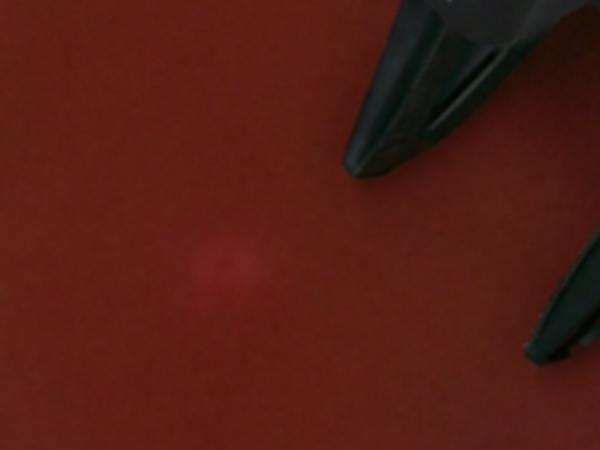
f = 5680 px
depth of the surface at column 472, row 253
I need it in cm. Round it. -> about 93 cm
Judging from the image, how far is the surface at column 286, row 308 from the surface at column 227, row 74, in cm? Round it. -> about 4 cm
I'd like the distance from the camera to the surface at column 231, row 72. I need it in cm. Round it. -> about 95 cm
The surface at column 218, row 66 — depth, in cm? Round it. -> about 95 cm
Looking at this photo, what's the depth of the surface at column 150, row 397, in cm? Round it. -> about 92 cm
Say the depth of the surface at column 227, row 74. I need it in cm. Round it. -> about 95 cm
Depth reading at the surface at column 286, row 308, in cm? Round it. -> about 93 cm
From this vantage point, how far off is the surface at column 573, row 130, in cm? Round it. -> about 94 cm
